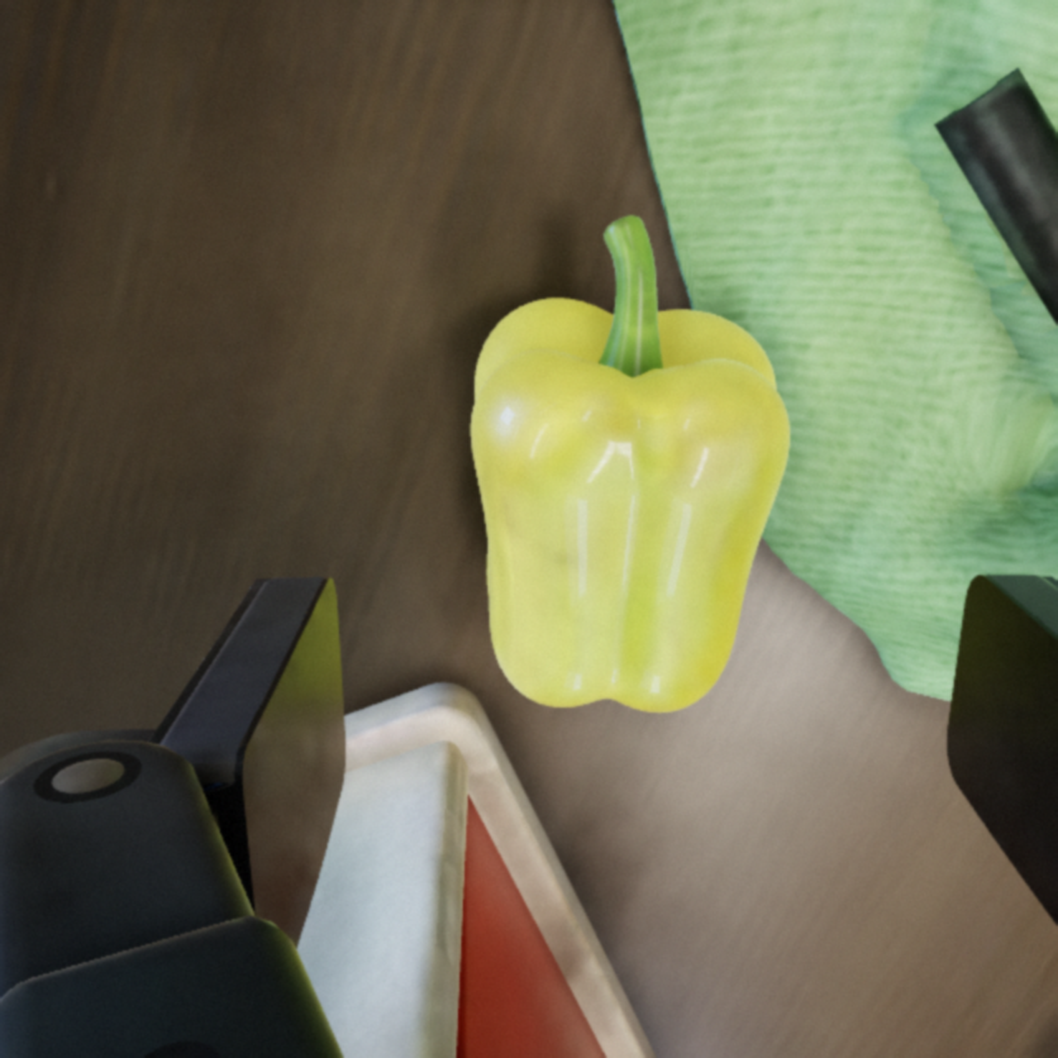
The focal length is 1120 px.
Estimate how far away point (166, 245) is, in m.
0.18
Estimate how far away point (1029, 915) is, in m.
0.23
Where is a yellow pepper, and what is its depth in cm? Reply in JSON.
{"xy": [605, 470], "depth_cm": 14.3}
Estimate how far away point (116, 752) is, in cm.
6.8
